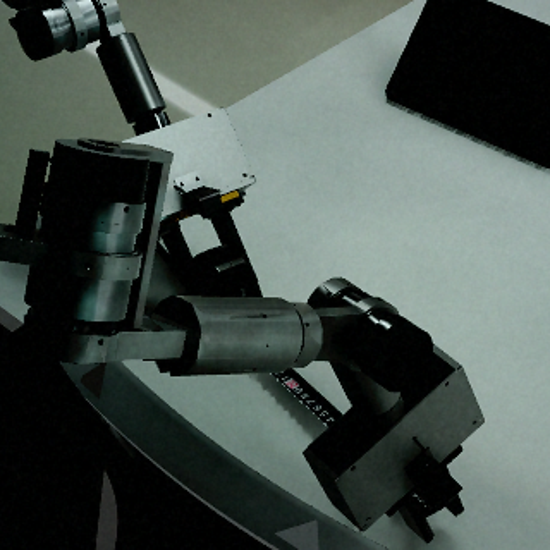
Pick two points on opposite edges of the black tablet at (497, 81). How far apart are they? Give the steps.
Actual span ≈ 15.1 cm
Endpoints: (474, 136), (526, 15)
Span in the image = √((526 - 474)² + (136 - 15)²) = 132 px
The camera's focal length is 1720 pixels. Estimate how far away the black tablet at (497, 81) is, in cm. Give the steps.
Distance = focal length · actual span / span in the image = 1720 · 15.1 / 132 = 196.8 cm
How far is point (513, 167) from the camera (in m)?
1.96
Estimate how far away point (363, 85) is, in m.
2.06
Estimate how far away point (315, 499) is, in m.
1.56
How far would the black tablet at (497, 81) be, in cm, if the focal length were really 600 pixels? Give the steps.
Distance = focal length · actual span / span in the image = 600 · 15.1 / 132 = 68.6 cm
